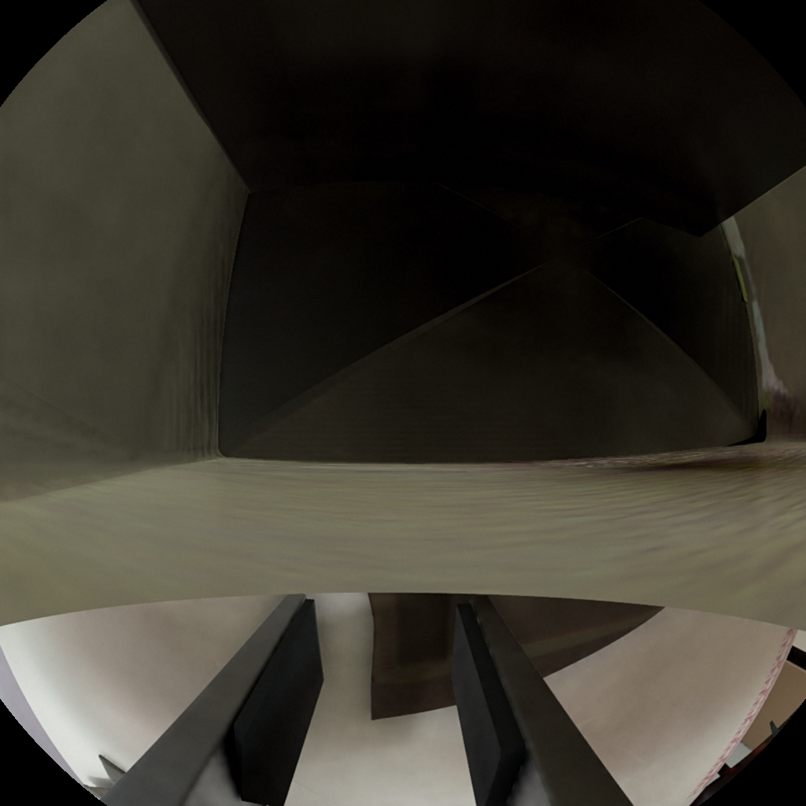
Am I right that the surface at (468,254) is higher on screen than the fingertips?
Yes
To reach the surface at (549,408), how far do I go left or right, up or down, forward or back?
4.1 cm right; 5.3 cm up; 1.5 cm forward
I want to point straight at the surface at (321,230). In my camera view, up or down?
Up
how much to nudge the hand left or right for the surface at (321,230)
1.9 cm left
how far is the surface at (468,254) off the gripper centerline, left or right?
2.1 cm right
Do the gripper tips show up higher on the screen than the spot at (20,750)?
Yes
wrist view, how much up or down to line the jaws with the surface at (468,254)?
9.4 cm up
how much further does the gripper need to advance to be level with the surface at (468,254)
1.5 cm
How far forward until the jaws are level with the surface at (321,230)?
1.5 cm
